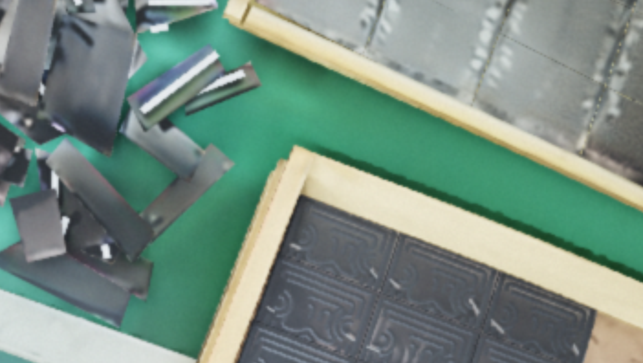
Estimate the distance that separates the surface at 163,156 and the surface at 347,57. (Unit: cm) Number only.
16.4
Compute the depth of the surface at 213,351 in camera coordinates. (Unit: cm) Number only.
84.6
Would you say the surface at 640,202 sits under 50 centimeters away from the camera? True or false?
False.
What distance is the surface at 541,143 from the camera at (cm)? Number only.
95.9
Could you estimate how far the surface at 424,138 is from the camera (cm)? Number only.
96.5
